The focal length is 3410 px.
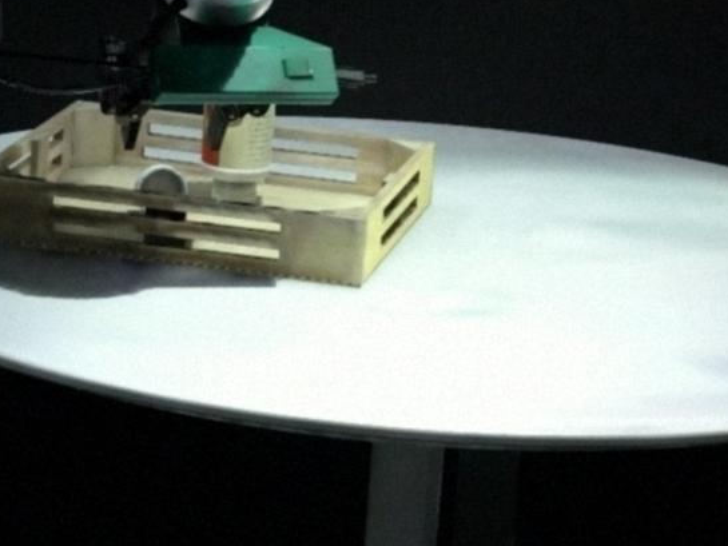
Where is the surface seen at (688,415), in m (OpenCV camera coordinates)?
(0.211, 0.093, 2.215)

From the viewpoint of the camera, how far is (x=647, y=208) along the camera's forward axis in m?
2.766

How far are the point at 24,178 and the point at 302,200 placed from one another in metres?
0.283

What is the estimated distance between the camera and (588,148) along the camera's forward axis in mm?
2968

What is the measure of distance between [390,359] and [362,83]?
0.234 meters

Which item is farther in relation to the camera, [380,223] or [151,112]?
[151,112]

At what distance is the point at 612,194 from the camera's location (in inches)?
110.53

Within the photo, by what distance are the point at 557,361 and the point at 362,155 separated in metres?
0.450

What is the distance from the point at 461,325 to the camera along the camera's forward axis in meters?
2.387

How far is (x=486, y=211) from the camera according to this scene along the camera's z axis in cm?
271.8

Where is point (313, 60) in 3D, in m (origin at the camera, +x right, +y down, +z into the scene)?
(-0.036, -0.150, 2.404)

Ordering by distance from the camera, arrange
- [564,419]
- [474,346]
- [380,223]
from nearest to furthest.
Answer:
[564,419] → [474,346] → [380,223]

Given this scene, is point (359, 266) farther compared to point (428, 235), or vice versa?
point (428, 235)

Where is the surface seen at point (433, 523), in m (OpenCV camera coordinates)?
(0.054, 0.193, 2.625)

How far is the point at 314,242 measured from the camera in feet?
8.068

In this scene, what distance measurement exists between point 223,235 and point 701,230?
440 mm

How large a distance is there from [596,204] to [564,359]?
1.519 feet

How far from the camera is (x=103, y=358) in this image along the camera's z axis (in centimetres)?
224.4

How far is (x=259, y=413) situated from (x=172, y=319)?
0.677 feet

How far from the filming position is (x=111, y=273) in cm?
245.4

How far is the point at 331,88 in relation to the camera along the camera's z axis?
239.9 cm

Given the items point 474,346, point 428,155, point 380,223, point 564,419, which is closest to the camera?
point 564,419

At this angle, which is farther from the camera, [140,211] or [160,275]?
[140,211]
